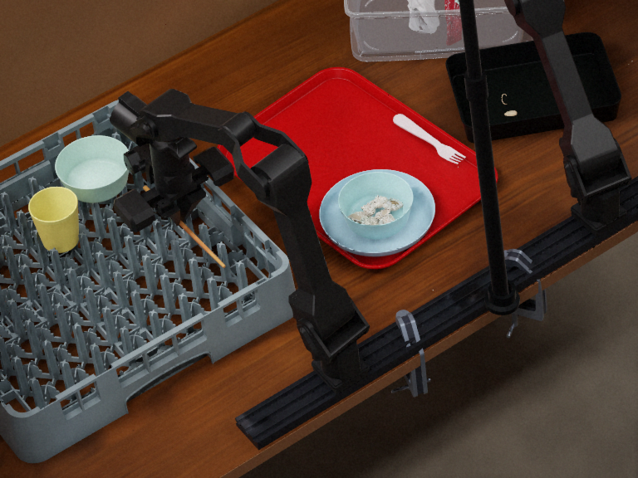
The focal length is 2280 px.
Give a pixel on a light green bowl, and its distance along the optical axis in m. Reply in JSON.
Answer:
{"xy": [95, 167], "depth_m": 3.641}

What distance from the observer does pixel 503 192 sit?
366.3cm

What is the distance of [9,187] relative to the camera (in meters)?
3.689

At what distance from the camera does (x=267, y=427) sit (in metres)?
3.353

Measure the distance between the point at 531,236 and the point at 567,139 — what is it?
187mm

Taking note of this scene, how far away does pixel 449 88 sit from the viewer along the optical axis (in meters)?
3.839

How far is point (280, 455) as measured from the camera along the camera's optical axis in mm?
4304

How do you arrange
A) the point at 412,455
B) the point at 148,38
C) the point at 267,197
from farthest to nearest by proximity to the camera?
the point at 412,455 > the point at 148,38 > the point at 267,197

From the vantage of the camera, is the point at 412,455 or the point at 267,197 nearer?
the point at 267,197

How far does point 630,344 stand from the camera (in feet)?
14.490

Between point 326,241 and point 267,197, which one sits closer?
point 267,197

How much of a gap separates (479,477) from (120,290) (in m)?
1.010

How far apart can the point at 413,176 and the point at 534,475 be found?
31.15 inches

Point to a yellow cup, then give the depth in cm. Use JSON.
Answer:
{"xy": [56, 231], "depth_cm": 349.8}

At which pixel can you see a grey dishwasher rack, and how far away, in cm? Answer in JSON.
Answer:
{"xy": [105, 403], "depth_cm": 337.5}

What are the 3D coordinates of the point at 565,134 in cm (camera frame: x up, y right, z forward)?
(16.0, 37.9, 350.3)

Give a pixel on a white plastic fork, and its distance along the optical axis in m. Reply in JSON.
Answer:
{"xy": [401, 122], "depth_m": 3.778}

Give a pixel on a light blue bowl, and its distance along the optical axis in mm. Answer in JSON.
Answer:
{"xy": [355, 193], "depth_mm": 3648}

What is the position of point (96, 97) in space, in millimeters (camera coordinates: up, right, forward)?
(242, -380, 3896)

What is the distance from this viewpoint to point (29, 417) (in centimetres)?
329.5

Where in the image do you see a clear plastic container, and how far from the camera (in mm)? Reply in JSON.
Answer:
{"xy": [434, 55], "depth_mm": 3882}

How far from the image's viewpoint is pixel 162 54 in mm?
3935

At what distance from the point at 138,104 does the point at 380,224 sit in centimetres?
45.8
